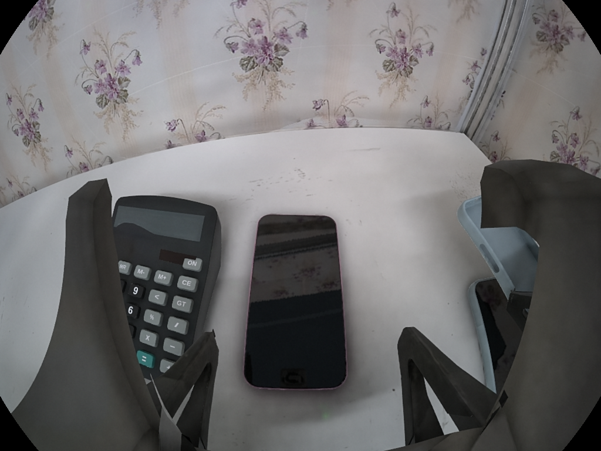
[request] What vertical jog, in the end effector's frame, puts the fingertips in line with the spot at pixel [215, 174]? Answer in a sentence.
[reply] In the gripper's frame, the spot at pixel [215, 174] sits relative to its pointing line, up or down, at 2.2 centimeters up.
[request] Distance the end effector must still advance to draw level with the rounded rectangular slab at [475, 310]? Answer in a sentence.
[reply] Measured along the approach axis, the fingertips are short of the rounded rectangular slab at [475, 310] by 4.1 centimeters.
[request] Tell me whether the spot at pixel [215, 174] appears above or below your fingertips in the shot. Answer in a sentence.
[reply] In the shot, the spot at pixel [215, 174] is above the fingertips.
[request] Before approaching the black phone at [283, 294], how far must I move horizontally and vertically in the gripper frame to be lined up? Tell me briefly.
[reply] Shift 1.6 centimeters left and 3.3 centimeters down.
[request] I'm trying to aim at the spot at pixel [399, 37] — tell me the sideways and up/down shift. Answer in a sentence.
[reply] Relative to where the gripper currently aims, the spot at pixel [399, 37] lies 14.7 centimeters right and 21.8 centimeters up.
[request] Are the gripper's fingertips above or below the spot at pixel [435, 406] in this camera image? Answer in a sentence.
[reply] In the camera image, the gripper's fingertips are above the spot at pixel [435, 406].
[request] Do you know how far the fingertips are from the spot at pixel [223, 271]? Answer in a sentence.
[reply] From the fingertips, the distance to the spot at pixel [223, 271] comes to 11.1 centimeters.
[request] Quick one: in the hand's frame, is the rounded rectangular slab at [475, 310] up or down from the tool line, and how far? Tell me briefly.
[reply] Move 4.9 centimeters down.
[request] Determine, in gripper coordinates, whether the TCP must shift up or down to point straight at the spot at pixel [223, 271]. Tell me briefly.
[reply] Move the gripper down.
